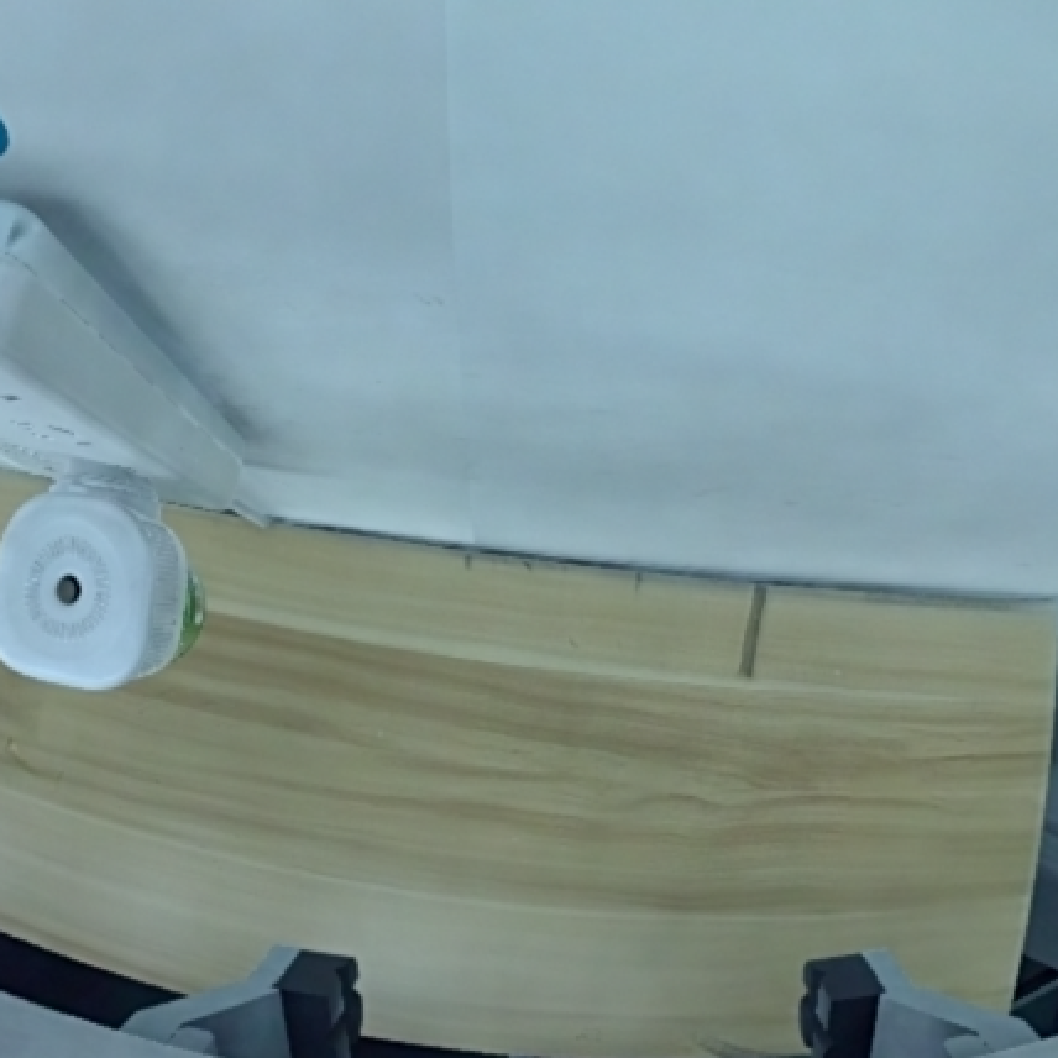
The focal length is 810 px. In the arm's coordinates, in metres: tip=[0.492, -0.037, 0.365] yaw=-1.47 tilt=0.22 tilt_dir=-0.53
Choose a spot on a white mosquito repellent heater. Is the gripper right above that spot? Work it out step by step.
White mosquito repellent heater: at (112, 567)
Spot straight below the gripper: (516, 766)
Error right in the image ≈ -0.123 m
Error up in the image ≈ 0.080 m
Image right, in the arm's axes = (cos(yaw), sin(yaw)) = (cos(-1.47), sin(-1.47)) = (0.101, -0.995)
Image up, in the arm's axes = (-sin(yaw), cos(yaw)) = (0.995, 0.101)
Move = error right × image right + error up × image up = -0.123 × (0.101, -0.995) + 0.080 × (0.995, 0.101) = (0.067, 0.130) m
New position = tip + move = (0.492, -0.037) + (0.067, 0.130) = (0.559, 0.093) m
Distance to move = √(0.067² + 0.130²) = 0.146 m
Lined up (within 0.02 m)? 0.146 ≥ 0.02, so no
